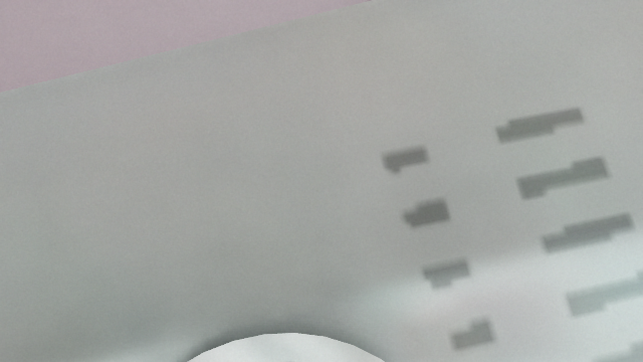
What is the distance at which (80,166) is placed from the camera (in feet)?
0.460

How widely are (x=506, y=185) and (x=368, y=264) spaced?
34 millimetres

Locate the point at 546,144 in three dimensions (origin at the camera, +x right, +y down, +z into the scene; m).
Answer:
(0.047, -0.008, 0.150)

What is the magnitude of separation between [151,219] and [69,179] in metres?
0.018

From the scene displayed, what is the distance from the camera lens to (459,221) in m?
0.142

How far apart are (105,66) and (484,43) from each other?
82mm

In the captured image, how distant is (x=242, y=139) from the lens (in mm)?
145

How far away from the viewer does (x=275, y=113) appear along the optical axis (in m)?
0.148

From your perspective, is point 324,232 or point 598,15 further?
point 598,15

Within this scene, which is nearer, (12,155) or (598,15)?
(12,155)

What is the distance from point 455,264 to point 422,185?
1.7 cm

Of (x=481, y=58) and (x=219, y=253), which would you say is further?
(x=481, y=58)

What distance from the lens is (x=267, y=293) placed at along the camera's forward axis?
0.439 ft

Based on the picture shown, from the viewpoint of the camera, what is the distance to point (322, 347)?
0.396 ft

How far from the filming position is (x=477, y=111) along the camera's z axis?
15.1 centimetres

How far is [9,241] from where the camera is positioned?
0.134 meters

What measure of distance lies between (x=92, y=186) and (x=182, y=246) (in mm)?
22

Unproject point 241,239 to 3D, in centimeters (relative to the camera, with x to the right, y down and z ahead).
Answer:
(-1.5, 1.1, 13.7)

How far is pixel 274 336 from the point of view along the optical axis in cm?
12.2

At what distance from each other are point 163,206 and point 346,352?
0.046 m

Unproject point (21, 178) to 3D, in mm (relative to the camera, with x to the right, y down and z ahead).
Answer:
(-58, 0, 138)
